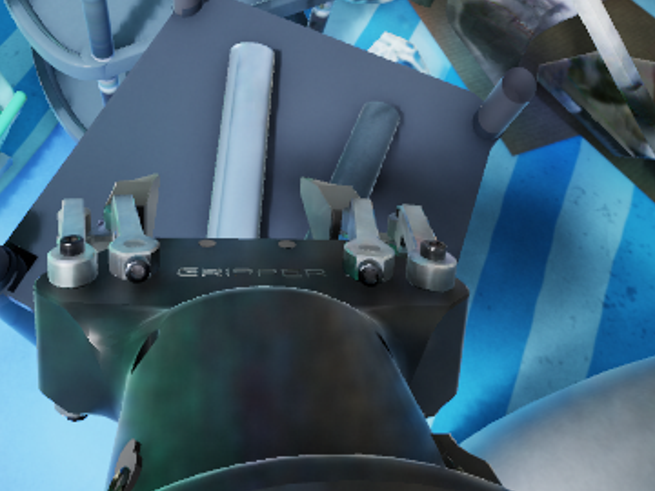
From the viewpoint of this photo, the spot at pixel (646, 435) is fifty-three centimetres away.
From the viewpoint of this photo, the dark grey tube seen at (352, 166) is thirty-eight centimetres away.
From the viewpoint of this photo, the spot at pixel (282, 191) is thirty-nine centimetres away.
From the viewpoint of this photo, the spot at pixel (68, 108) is seventy-seven centimetres away.
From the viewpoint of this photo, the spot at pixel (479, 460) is eight centimetres away.
